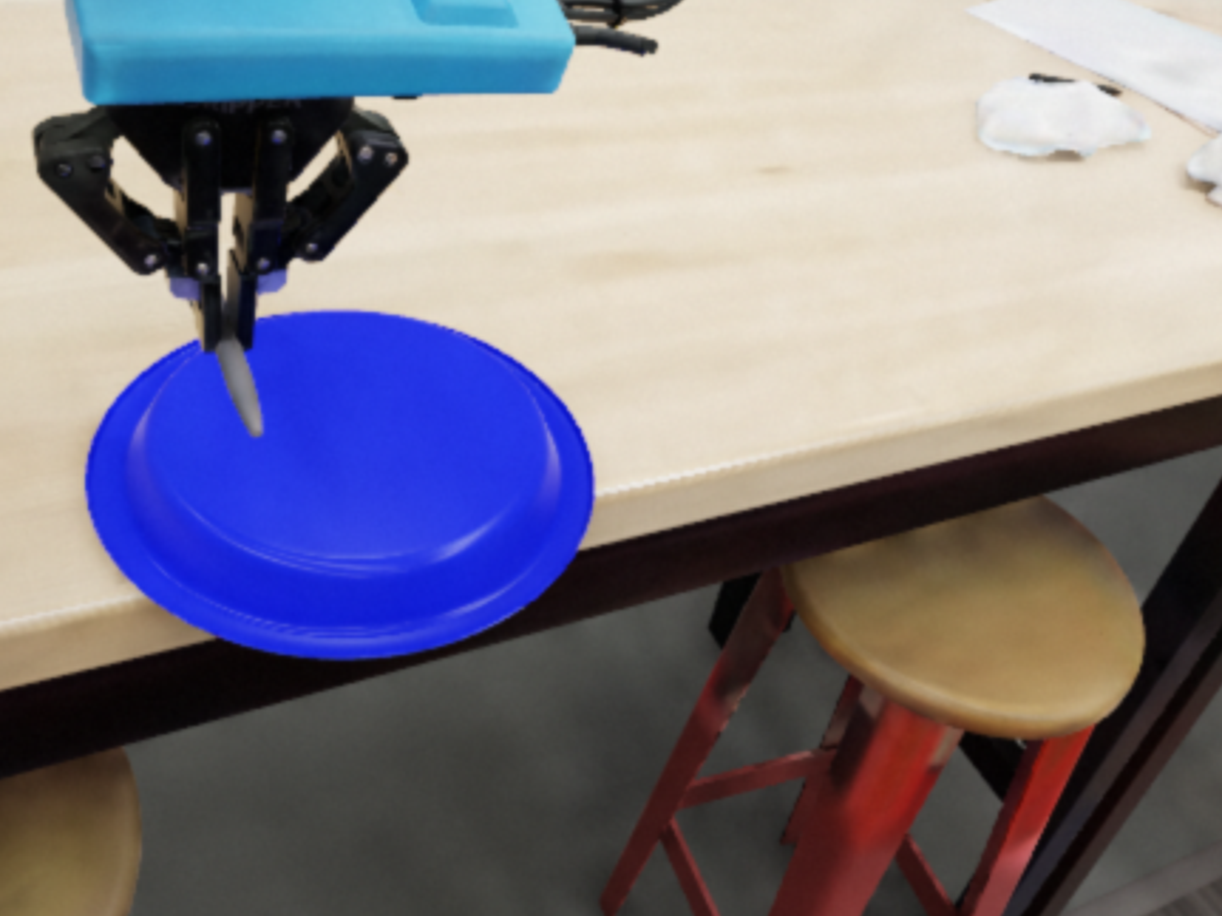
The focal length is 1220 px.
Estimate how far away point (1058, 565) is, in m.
1.046
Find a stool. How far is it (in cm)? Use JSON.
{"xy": [1030, 625], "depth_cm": 98.3}
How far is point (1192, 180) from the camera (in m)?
0.976
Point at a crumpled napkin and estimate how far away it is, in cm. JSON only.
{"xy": [1041, 114], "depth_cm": 96.2}
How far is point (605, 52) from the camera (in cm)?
98.4
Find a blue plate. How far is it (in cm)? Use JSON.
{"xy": [367, 514], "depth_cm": 49.7}
